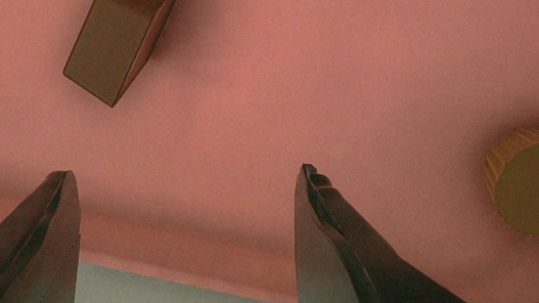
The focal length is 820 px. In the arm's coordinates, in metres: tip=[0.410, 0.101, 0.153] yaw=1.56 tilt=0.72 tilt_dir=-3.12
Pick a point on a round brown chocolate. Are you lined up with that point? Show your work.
Round brown chocolate: at (526, 178)
Spot straight below the gripper: (208, 74)
Offset right in the image ≈ 0.079 m
Offset up in the image ≈ -0.023 m
Image right, in the arm's axes = (cos(yaw), sin(yaw)) = (cos(1.56), sin(1.56)) = (0.011, 1.000)
Image up, in the arm's axes = (-sin(yaw), cos(yaw)) = (-1.000, 0.011)
Move = offset right * image right + offset up * image up = 0.079 * (0.011, 1.000) + (-0.023) * (-1.000, 0.011) = (0.024, 0.079) m
Goal = tip + move = (0.410, 0.101) + (0.024, 0.079) = (0.434, 0.180) m
Distance to move = sqrt(0.024^2 + 0.079^2) = 0.083 m
Lined up (within 0.02 m)? 0.083 >= 0.02, so no
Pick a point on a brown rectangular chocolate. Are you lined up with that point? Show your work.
Brown rectangular chocolate: at (109, 72)
Spot straight below the gripper: (208, 74)
Offset right in the image ≈ -0.022 m
Offset up in the image ≈ 0.005 m
Image right, in the arm's axes = (cos(yaw), sin(yaw)) = (cos(1.56), sin(1.56)) = (0.011, 1.000)
Image up, in the arm's axes = (-sin(yaw), cos(yaw)) = (-1.000, 0.011)
Move = offset right * image right + offset up * image up = -0.022 * (0.011, 1.000) + 0.005 * (-1.000, 0.011) = (-0.005, -0.022) m
Goal = tip + move = (0.410, 0.101) + (-0.005, -0.022) = (0.405, 0.079) m
Distance to move = sqrt((-0.005)^2 + (-0.022)^2) = 0.023 m
Lined up (within 0.02 m)? 0.023 >= 0.02, so no
